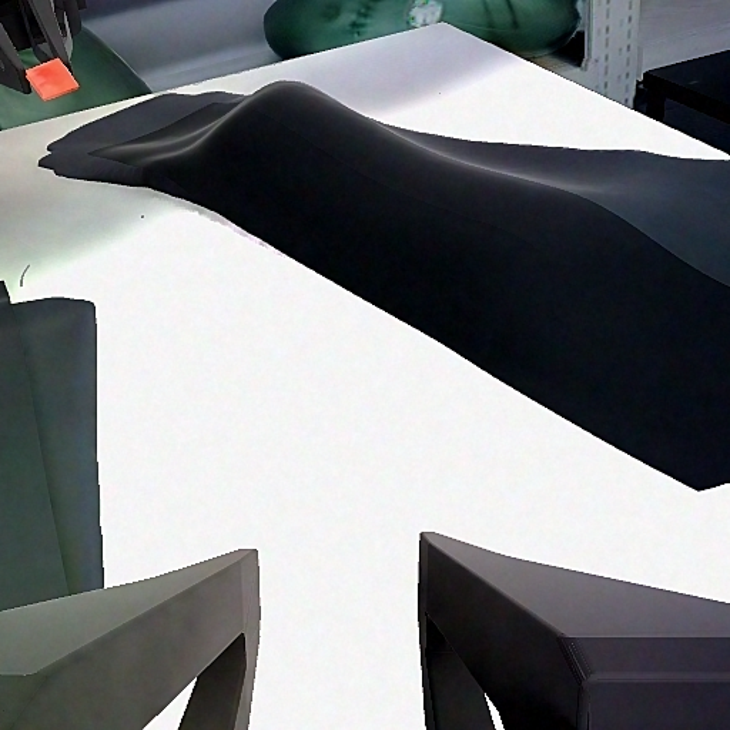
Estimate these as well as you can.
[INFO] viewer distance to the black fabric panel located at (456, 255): 14.8 inches
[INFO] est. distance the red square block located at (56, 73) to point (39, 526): 7.6 inches
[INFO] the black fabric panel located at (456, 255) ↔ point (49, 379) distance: 8.0 inches
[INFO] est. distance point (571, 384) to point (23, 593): 8.8 inches
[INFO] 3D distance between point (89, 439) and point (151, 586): 11.0 inches
